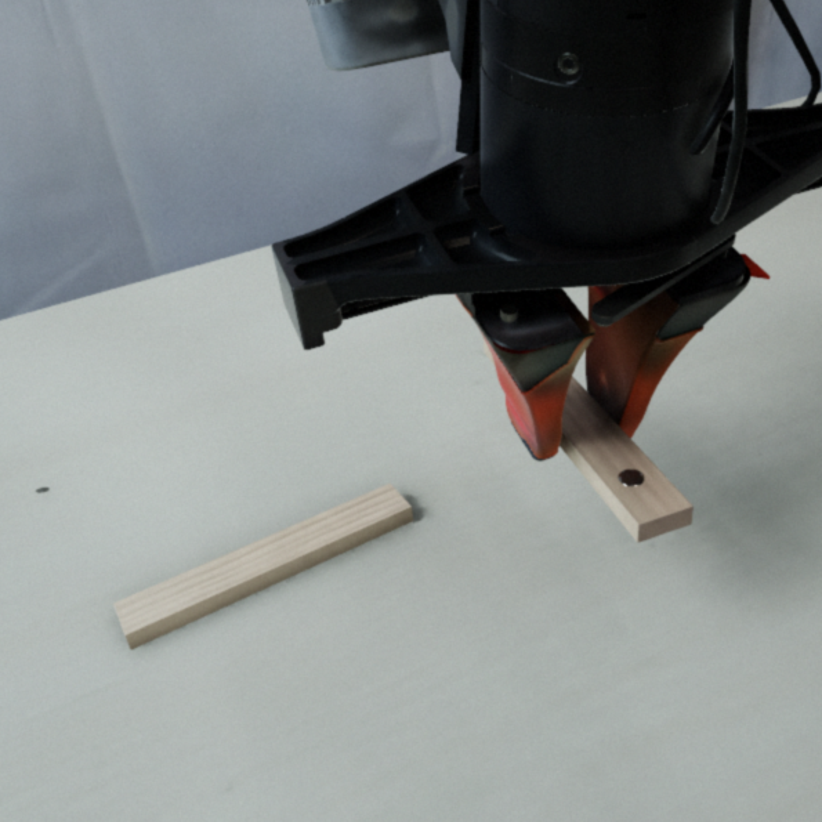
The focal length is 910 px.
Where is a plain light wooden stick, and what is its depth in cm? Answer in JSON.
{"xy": [337, 525], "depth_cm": 33.5}
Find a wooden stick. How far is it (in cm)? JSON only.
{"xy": [622, 473], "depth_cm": 26.5}
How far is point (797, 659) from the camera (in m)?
0.273
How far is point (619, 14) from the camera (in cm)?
17.4
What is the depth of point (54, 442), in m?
0.417
